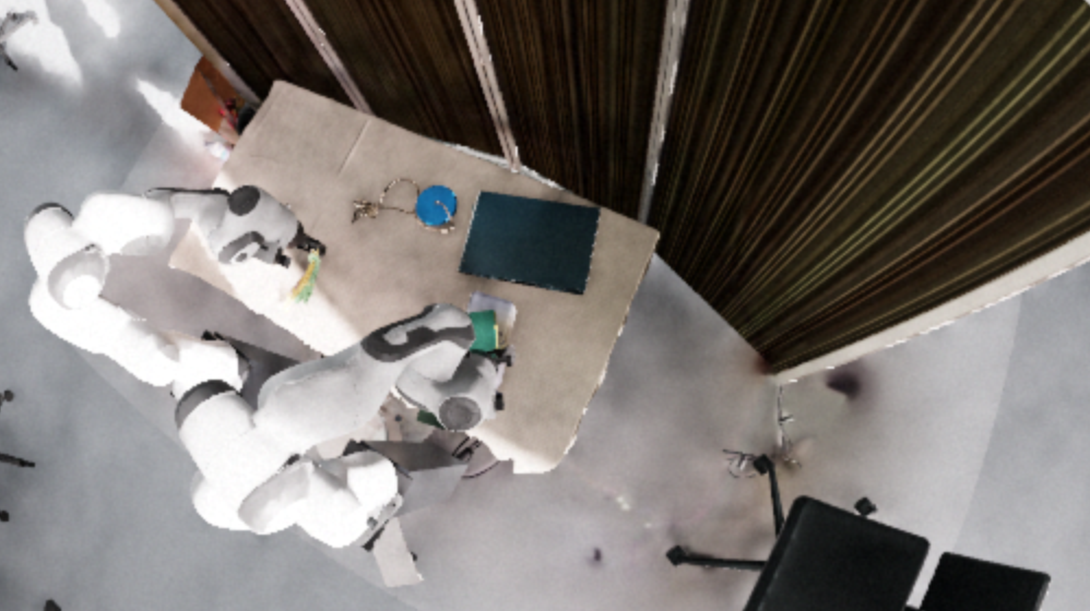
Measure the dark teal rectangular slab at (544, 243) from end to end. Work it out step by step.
Physical span ≈ 30.0 cm
Edges: (467, 229), (591, 252)
Span in the image = √((591 − 467)² + (252 − 229)²) = 126 px
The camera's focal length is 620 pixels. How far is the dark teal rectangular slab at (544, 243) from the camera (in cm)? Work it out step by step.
Distance from the camera = focal length × physical span ÷ span in the image = 620 × 30.0 ÷ 126 = 147.6 cm
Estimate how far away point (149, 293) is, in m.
2.18
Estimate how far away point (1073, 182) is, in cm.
53.9
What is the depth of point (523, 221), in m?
1.46
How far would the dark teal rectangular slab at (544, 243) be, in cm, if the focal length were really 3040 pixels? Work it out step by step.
Distance from the camera = focal length × physical span ÷ span in the image = 3040 × 30.0 ÷ 126 = 723.8 cm
